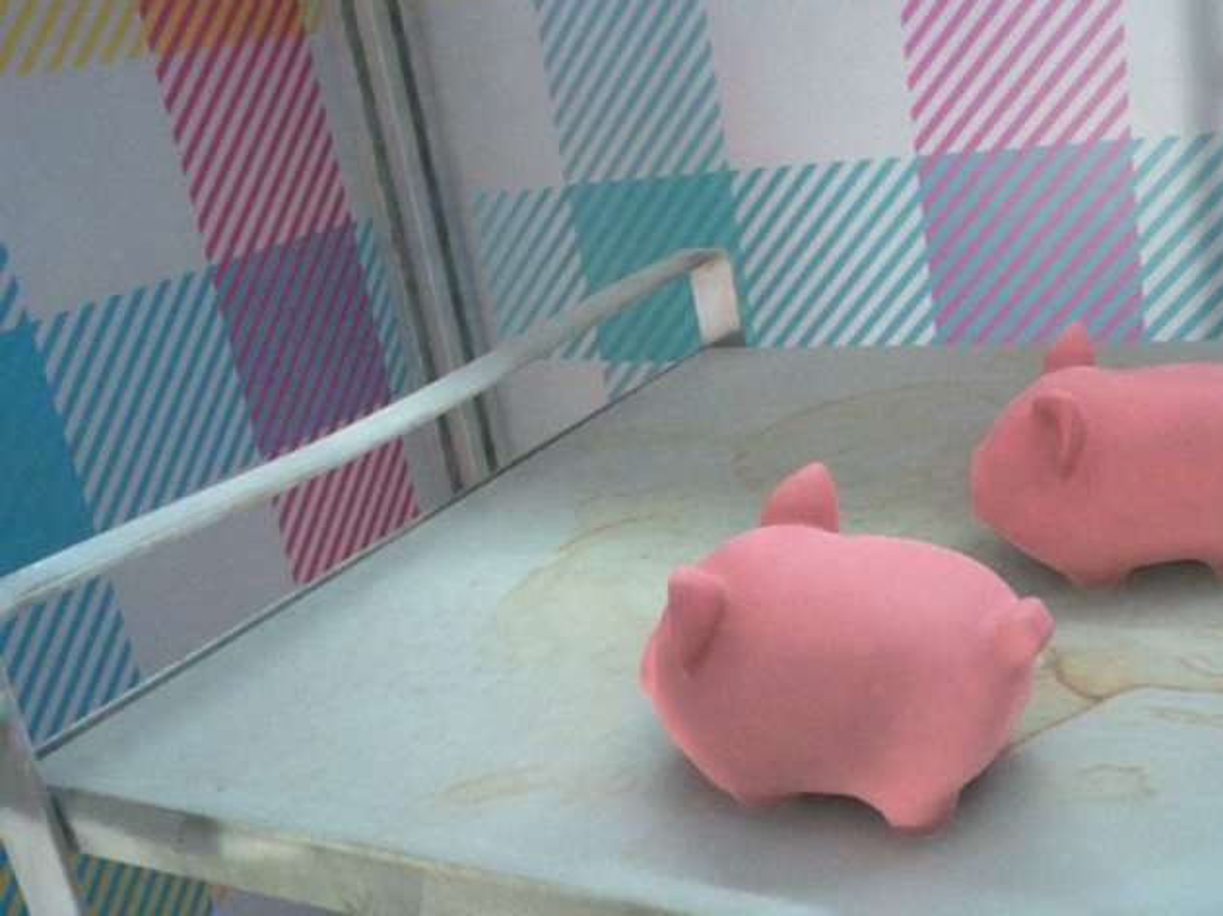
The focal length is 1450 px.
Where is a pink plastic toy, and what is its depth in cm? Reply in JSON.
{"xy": [1152, 476], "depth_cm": 18.9}
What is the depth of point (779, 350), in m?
0.342
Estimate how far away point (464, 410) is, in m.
0.710
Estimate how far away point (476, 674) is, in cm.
20.3
